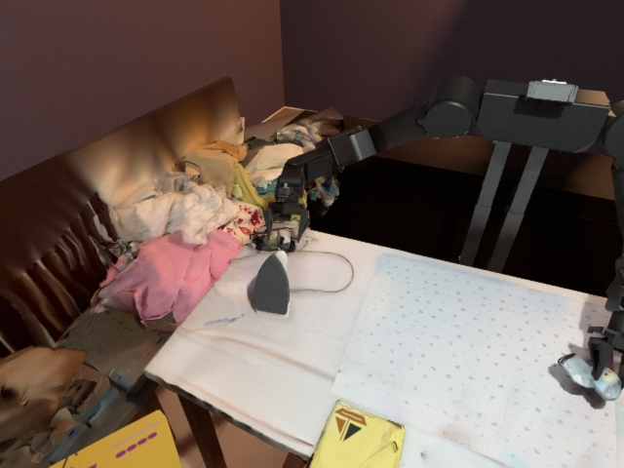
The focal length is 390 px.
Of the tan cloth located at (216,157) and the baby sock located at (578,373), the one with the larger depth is the tan cloth.
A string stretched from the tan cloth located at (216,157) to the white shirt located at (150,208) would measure 36.4 centimeters.
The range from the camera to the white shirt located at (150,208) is 148.8 centimeters.
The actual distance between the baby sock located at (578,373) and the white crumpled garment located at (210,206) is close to 128.6 centimeters.
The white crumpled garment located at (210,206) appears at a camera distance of 155.8 centimeters.
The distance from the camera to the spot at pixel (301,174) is 112.3 centimeters.
